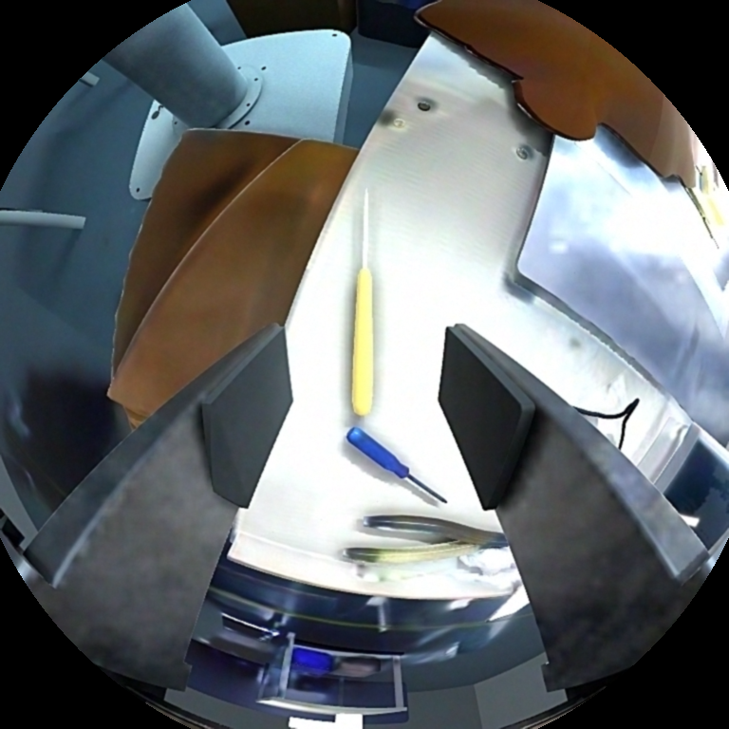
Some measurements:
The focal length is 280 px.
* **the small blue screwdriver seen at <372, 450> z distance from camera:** 166 mm
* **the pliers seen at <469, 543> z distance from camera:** 196 mm
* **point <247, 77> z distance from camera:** 361 mm
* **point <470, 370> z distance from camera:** 67 mm
